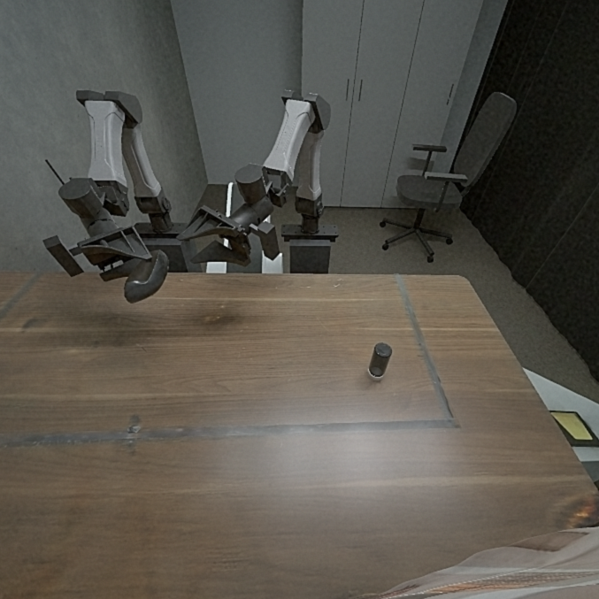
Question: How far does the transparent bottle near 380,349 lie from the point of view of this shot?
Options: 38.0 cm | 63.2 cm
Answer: 63.2 cm

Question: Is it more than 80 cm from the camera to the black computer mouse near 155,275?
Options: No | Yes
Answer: No

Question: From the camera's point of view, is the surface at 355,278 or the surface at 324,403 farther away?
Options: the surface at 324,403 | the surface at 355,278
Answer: the surface at 355,278

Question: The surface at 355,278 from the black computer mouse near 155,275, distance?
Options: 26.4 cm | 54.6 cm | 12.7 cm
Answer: 54.6 cm

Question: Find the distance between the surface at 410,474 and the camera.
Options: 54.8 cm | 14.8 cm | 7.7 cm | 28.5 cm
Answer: 54.8 cm

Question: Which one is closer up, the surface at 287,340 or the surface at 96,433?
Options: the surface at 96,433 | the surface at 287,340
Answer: the surface at 96,433

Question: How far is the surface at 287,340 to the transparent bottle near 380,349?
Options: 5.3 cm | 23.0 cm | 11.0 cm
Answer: 23.0 cm

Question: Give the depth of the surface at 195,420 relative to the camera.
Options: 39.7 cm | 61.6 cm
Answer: 61.6 cm

